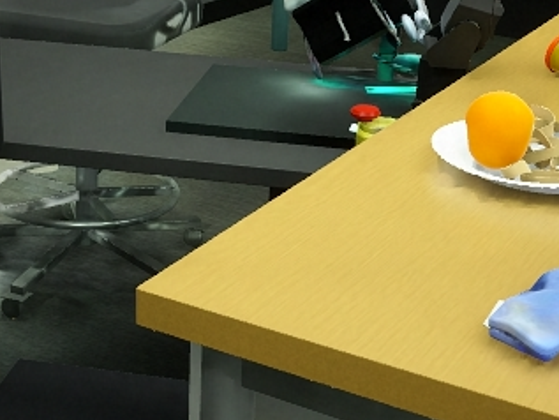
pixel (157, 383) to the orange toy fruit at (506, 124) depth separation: 933 mm
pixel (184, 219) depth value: 3009 mm
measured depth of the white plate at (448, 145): 1209 mm
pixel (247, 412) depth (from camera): 932 mm
